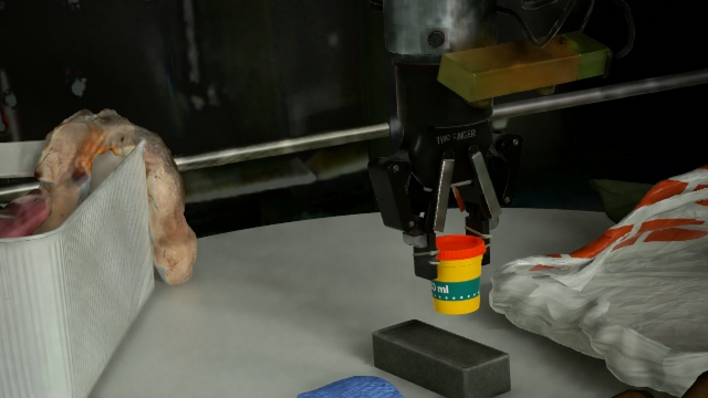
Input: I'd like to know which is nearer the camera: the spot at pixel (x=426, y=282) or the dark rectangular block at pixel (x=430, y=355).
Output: The dark rectangular block at pixel (x=430, y=355) is closer.
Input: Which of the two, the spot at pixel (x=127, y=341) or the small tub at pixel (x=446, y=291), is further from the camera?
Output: It's the spot at pixel (x=127, y=341).
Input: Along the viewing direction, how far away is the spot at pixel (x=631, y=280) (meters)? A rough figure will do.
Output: 1.4 metres or so.
